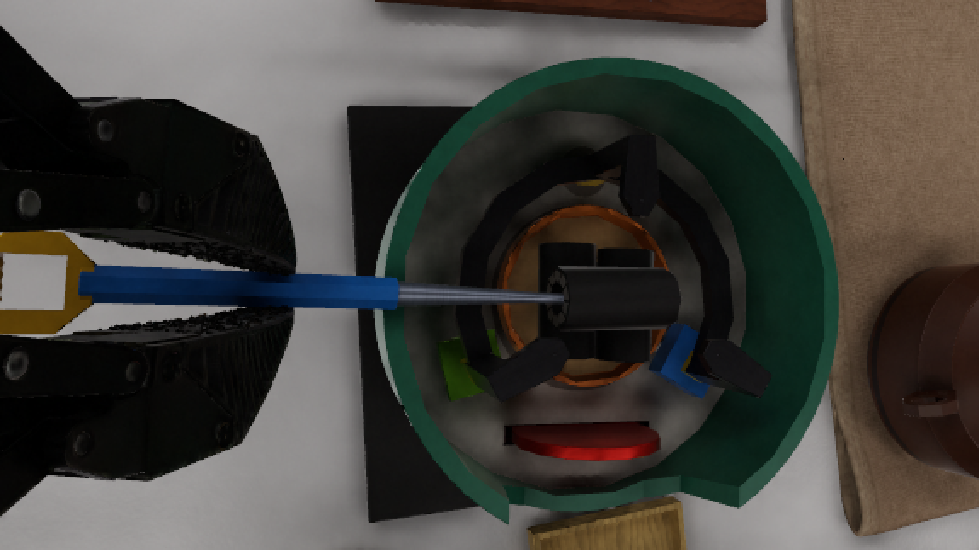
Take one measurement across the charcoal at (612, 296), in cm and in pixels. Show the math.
Actual size ≈ 2.3 cm
Opposite edges: (612, 267), (612, 329)
Size in the image = 329 − 267 = 62 px
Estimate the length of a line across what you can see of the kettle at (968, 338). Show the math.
Actual size ≈ 10.7 cm
Opposite edges: (968, 264), (968, 476)
Size in the image = 476 − 264 = 212 px
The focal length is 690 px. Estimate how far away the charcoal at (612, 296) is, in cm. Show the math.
Depth = focal length × actual size / size in the image = 690 × 2.3 / 62 = 25.6 cm
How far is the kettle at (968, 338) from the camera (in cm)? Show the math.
Depth = focal length × actual size / size in the image = 690 × 10.7 / 212 = 34.8 cm
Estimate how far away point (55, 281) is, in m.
0.291
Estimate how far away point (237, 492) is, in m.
0.306
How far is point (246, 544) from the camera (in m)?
0.306
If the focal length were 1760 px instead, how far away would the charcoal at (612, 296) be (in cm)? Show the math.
Depth = focal length × actual size / size in the image = 1760 × 2.3 / 62 = 65.3 cm
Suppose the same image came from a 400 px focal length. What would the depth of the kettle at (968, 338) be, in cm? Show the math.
Depth = focal length × actual size / size in the image = 400 × 10.7 / 212 = 20.2 cm
